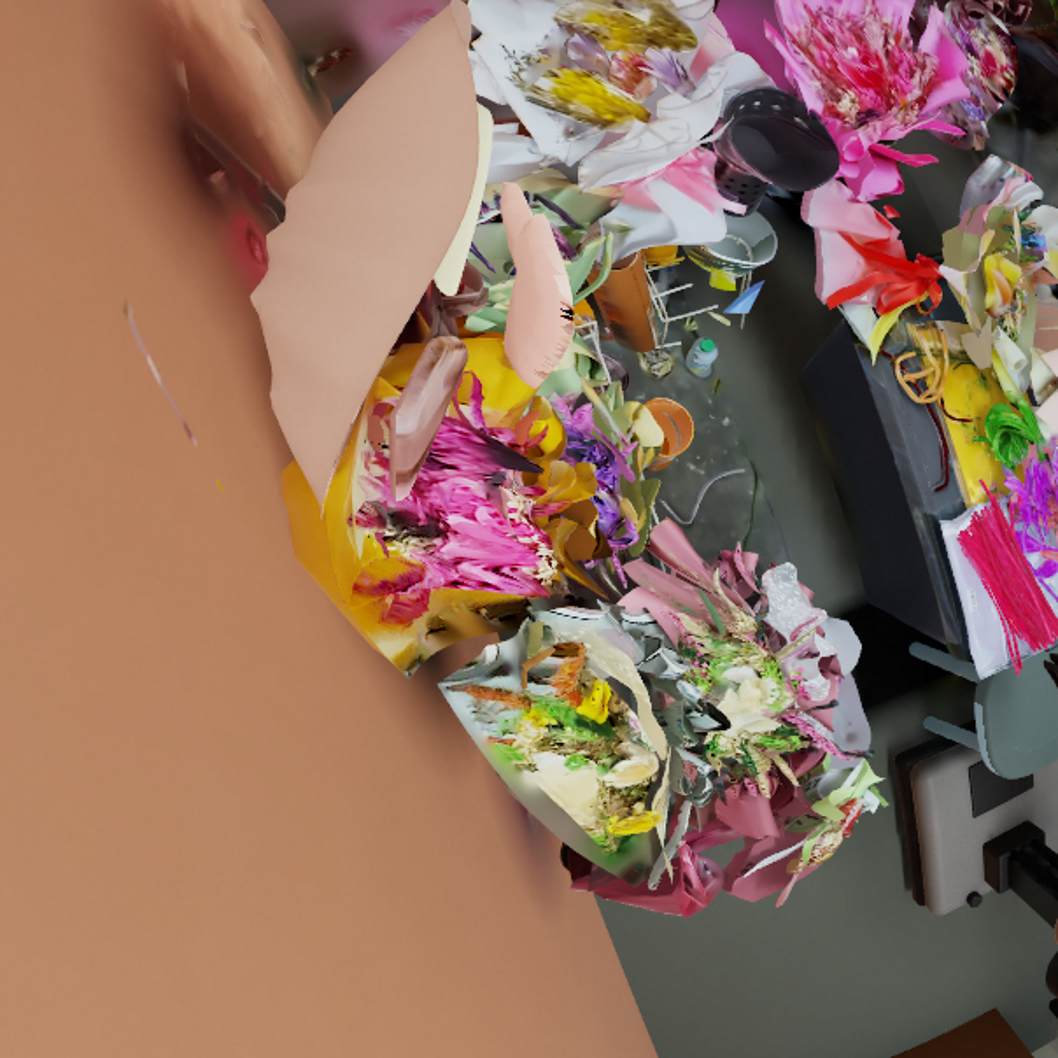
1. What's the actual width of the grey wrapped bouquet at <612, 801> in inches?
Around 9.4 in
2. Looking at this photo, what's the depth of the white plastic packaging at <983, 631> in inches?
Around 36.7 in
